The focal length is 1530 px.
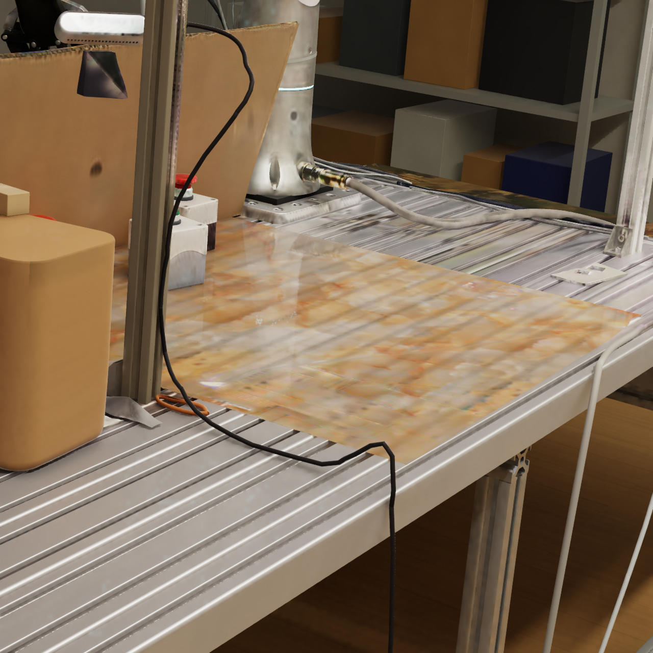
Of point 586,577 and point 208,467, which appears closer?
point 208,467

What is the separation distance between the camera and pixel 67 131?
1.781m

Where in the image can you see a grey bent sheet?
(130, 409)

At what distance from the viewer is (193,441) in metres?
1.401

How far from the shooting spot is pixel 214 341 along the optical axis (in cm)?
166.7

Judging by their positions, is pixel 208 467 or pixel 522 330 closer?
pixel 208 467

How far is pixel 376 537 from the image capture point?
1317mm

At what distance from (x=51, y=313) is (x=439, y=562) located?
67.44 inches

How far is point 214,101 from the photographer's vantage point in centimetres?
199.6

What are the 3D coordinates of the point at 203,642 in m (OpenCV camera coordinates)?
(-0.090, 0.231, 1.119)

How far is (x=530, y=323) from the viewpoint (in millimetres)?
1817

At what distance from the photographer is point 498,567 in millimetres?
1596

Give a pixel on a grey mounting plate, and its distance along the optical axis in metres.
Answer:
(586, 281), 2.000 metres

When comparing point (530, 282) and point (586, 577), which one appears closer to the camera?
point (530, 282)

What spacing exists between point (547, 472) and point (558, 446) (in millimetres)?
161

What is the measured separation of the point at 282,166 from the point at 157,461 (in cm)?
94.4

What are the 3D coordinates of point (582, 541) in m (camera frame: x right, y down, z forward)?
(0.501, 0.420, 2.997)

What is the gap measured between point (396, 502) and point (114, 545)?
26.6 cm

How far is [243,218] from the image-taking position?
2184mm
